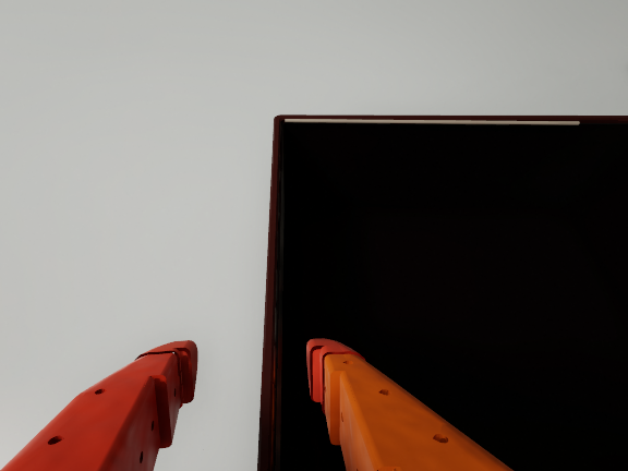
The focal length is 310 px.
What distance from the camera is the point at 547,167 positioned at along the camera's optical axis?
0.416ft

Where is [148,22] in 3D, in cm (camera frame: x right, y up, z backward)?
(-13.2, 16.9, -23.0)

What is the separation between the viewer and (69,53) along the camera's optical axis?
20.1 centimetres

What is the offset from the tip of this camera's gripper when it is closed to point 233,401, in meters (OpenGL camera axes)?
(-0.012, -0.028, -0.029)

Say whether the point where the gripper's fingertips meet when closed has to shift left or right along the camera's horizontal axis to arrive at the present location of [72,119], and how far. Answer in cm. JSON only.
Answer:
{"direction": "left", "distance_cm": 12.8}

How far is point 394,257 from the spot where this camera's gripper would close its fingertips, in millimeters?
78

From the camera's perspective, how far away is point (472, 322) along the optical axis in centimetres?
11.9

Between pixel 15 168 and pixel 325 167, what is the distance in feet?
0.530

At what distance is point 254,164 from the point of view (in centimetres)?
15.7

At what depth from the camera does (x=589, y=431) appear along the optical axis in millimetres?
104

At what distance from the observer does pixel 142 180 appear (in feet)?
0.478

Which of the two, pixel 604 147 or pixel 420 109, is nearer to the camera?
pixel 604 147

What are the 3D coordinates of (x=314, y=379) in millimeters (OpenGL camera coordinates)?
(0, -30, -64)

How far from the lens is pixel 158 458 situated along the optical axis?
0.293ft

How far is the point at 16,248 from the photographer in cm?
12.0

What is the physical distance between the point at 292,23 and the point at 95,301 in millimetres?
240

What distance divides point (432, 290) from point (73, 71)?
25.5 centimetres

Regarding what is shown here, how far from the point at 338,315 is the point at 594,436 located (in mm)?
82

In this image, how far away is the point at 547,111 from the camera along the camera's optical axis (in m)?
0.197

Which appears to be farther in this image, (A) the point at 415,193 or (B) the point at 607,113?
(B) the point at 607,113

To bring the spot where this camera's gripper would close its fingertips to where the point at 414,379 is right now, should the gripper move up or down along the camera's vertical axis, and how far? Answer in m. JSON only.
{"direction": "down", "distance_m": 0.020}

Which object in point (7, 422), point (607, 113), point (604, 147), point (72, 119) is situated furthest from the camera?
point (607, 113)

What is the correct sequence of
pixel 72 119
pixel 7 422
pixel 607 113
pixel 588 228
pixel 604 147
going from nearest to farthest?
pixel 7 422, pixel 604 147, pixel 588 228, pixel 72 119, pixel 607 113

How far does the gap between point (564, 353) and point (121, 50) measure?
0.297m

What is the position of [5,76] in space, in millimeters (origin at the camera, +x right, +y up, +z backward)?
(-207, 106, -182)

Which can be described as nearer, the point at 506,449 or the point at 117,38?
the point at 506,449

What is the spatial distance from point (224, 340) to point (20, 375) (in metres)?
0.071
